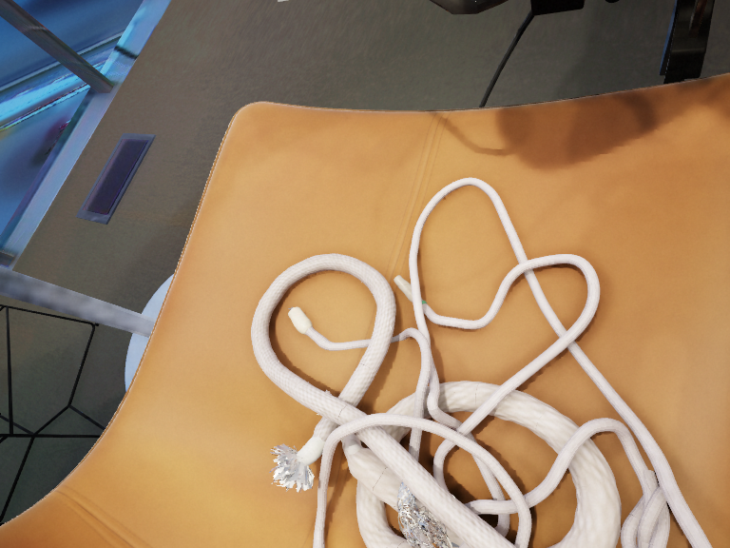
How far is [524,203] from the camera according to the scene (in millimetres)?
300

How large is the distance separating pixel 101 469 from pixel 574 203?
40.1cm

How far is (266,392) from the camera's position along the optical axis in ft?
1.099

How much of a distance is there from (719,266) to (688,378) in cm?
5.9

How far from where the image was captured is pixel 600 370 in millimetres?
232

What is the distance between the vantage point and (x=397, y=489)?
24.5 cm

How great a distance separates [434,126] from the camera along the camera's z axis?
1.193 feet

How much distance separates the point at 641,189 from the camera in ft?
0.839

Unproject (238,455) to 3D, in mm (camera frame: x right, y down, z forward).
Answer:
(-98, 140, 327)

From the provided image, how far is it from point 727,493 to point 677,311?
0.084m

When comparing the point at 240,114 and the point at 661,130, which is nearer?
the point at 661,130

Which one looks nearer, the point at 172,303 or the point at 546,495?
the point at 546,495

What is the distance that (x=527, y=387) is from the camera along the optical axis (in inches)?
9.92

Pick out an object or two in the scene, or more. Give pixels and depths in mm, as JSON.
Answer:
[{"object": "medium white cord", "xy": [328, 458], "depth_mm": 253}, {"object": "braided white rope", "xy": [292, 469], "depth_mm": 247}, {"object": "long white cord", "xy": [648, 519], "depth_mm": 188}]

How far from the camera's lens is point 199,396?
352 mm

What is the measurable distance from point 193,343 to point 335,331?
0.425 feet

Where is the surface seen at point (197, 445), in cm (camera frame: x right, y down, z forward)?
(-13.3, 13.6, 33.7)

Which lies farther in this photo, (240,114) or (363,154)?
(240,114)
